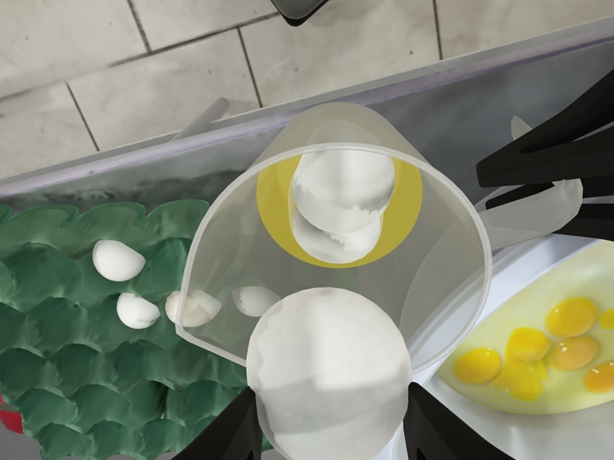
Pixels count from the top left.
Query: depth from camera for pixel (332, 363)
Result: 0.093m
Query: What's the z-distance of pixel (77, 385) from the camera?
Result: 0.385m
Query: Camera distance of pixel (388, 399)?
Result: 0.095m
